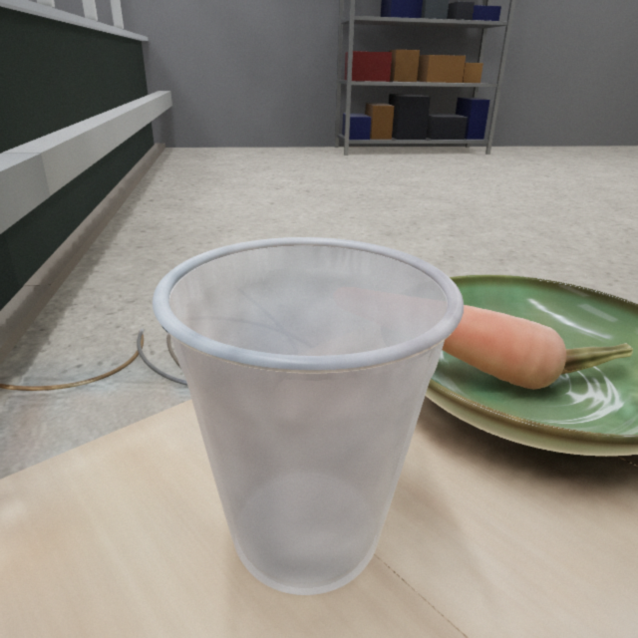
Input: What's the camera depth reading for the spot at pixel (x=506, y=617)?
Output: 19.3 centimeters
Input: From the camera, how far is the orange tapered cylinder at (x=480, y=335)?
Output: 29.4 centimeters
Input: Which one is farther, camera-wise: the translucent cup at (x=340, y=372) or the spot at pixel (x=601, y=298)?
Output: The spot at pixel (x=601, y=298)
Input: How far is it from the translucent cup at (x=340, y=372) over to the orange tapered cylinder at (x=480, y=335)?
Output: 18.5 centimeters
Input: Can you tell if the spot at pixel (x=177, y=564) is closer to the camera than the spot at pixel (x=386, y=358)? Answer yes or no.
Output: No
